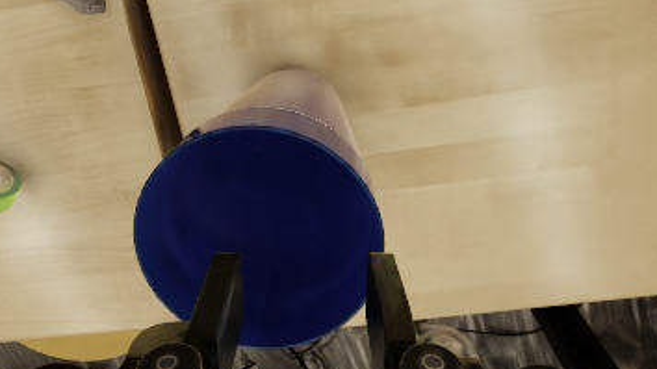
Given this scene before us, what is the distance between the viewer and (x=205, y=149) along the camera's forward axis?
0.241 m

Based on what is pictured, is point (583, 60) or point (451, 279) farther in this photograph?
point (451, 279)

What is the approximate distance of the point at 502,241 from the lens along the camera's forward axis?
1.138 feet

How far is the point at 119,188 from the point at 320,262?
17.4cm

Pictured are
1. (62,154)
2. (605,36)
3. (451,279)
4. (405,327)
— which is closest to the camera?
(405,327)

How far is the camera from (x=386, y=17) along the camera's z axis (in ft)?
0.950

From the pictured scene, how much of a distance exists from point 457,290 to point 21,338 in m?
0.322

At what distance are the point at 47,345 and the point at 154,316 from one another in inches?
21.86

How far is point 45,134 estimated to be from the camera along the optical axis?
1.057 ft

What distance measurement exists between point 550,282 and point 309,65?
21.8cm

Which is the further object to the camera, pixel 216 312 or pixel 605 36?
pixel 605 36

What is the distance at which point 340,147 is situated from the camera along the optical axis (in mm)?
175

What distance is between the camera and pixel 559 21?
0.289 meters

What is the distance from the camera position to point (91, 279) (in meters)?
0.366

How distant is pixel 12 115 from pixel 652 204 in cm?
41.0

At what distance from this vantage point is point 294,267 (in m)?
0.235

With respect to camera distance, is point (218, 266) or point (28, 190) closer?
point (218, 266)

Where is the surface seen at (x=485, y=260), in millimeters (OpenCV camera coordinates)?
(104, 49, 353)

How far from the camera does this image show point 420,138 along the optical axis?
31.9 cm

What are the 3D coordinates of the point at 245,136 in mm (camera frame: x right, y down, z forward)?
(-51, -31, 314)

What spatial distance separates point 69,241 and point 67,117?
91mm

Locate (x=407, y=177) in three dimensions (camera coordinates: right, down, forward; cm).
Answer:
(5.0, -0.6, 32.9)

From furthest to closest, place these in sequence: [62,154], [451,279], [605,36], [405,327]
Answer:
[451,279], [62,154], [605,36], [405,327]
